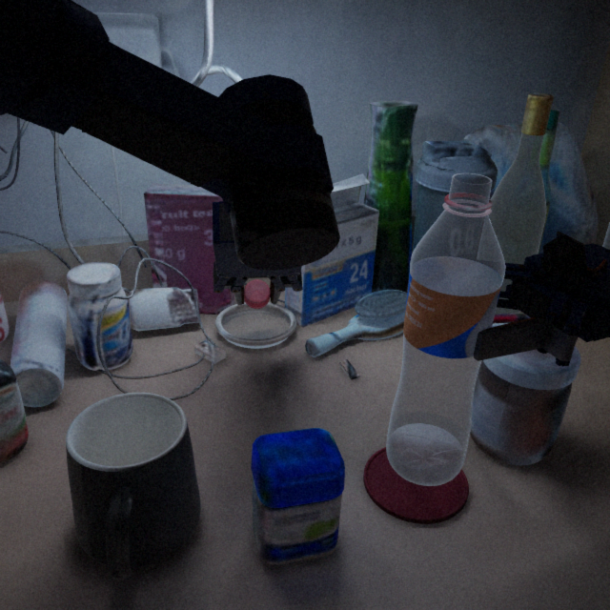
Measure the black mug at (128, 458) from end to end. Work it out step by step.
True size ~ 12.9 cm
Opposite edges: (119, 394), (145, 566)
Size in the image = sqrt((145 - 119)**2 + (566 - 394)**2) = 174 px
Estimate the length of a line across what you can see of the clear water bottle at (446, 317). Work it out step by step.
True size ~ 24.7 cm
Opposite edges: (411, 482), (477, 174)
Size in the image = sqrt((477 - 411)**2 + (482 - 174)**2) = 315 px
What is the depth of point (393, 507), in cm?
51.0
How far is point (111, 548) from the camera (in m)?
0.397
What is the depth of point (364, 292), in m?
0.817
